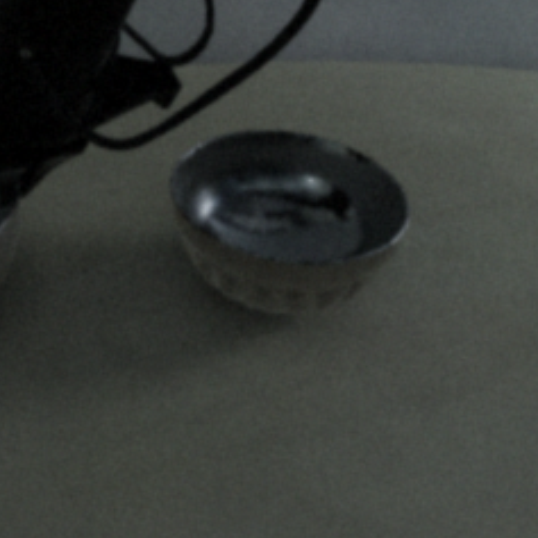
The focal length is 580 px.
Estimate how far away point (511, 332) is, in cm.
35.1
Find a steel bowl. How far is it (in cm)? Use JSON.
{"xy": [334, 209], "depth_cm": 38.2}
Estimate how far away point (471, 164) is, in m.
0.52
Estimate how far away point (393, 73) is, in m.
0.68
